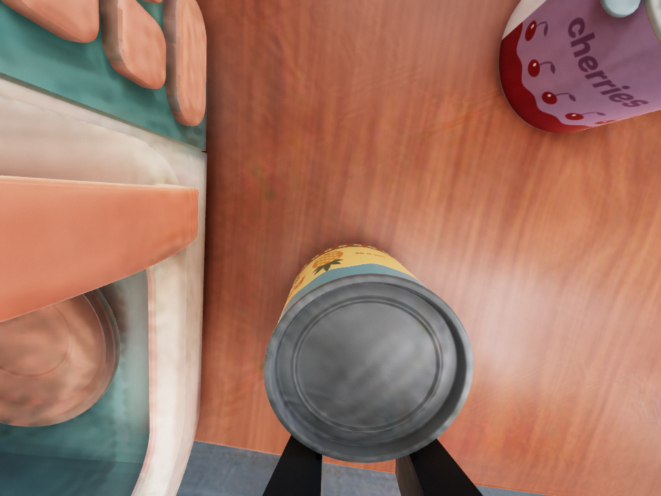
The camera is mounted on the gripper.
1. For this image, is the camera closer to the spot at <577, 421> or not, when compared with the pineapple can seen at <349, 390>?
no
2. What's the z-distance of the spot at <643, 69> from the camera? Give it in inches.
approximately 2.9 inches
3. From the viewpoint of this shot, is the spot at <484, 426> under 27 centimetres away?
yes
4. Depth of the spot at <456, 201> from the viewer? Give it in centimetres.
approximately 12.7 centimetres
